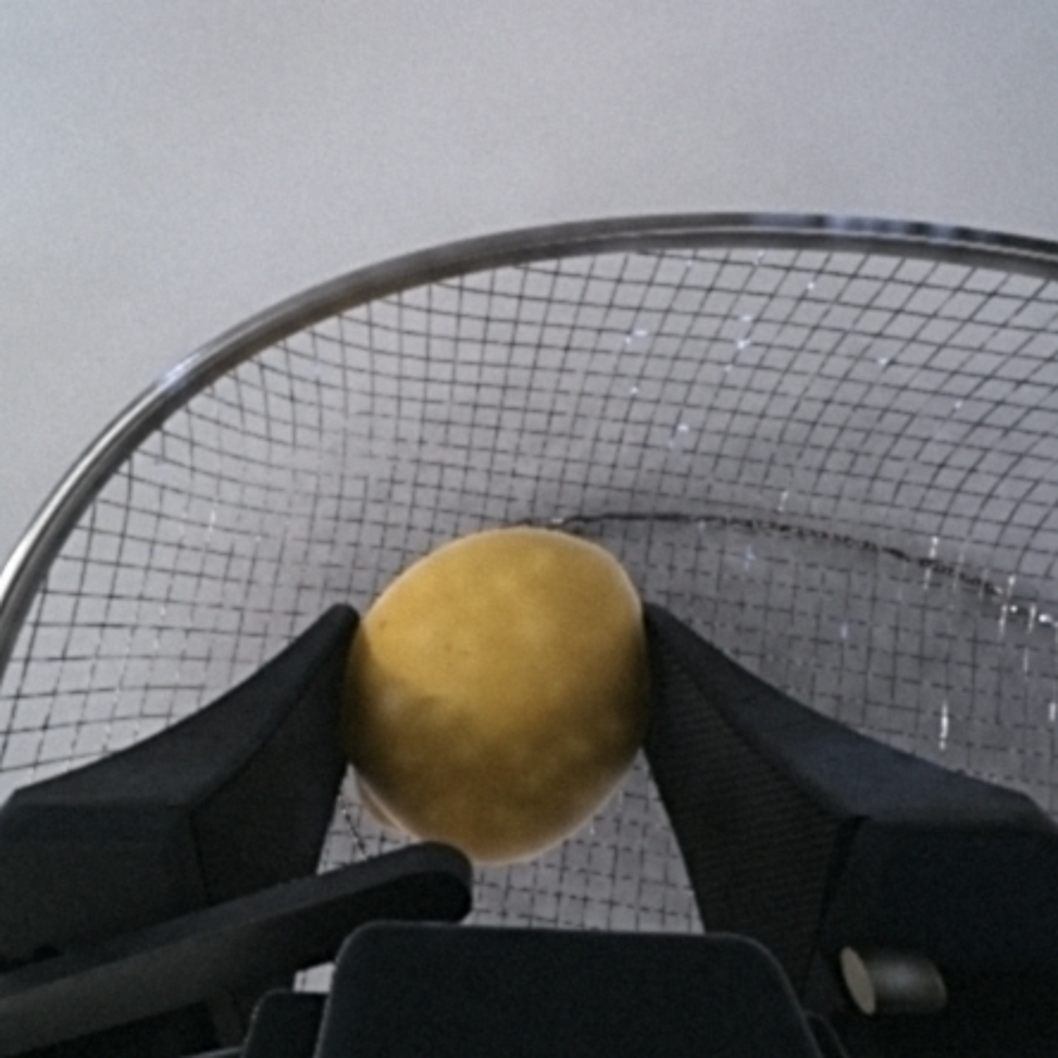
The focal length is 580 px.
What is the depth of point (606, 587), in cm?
10.6
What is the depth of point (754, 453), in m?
0.17
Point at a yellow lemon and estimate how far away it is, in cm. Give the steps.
Location: (449, 682)
Edge pixels: (495, 529), (495, 864)
Apparent span = 864 - 529 = 335 px
Actual span ~ 5.6 cm
Depth = focal length * actual span / apparent span = 580 * 5.6 / 335 = 9.7 cm
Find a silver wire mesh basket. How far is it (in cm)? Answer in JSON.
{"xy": [408, 268], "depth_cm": 10.6}
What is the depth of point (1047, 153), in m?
0.18
